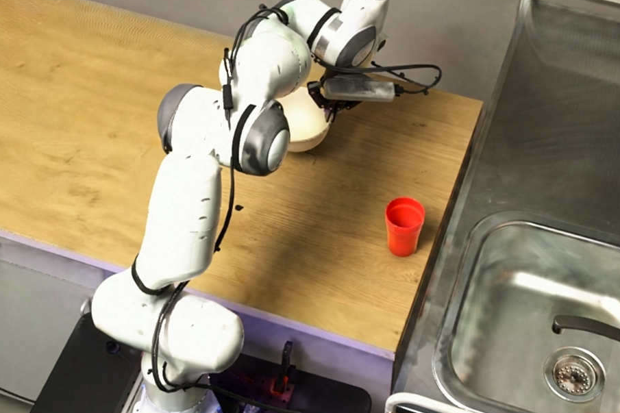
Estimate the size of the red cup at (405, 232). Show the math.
Real size ≈ 11.9 cm
Edge pixels: (405, 197), (405, 256)
Apparent size = 256 - 197 = 59 px
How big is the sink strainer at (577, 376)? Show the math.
Real size ≈ 8.2 cm
Edge pixels: (552, 376), (595, 376)
Apparent size = 595 - 552 = 43 px
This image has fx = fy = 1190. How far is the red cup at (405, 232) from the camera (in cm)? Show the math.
Distance from the camera = focal length · real size / apparent size = 1190 · 11.9 / 59 = 240.0 cm
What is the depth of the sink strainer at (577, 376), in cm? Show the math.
Distance from the camera = focal length · real size / apparent size = 1190 · 8.2 / 43 = 226.9 cm
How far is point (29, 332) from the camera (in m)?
2.67
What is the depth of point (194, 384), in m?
1.94
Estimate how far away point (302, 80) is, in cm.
194.9
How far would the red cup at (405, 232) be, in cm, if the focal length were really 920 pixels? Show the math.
Distance from the camera = focal length · real size / apparent size = 920 · 11.9 / 59 = 185.6 cm
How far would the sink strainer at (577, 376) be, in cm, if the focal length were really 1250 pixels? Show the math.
Distance from the camera = focal length · real size / apparent size = 1250 · 8.2 / 43 = 238.4 cm
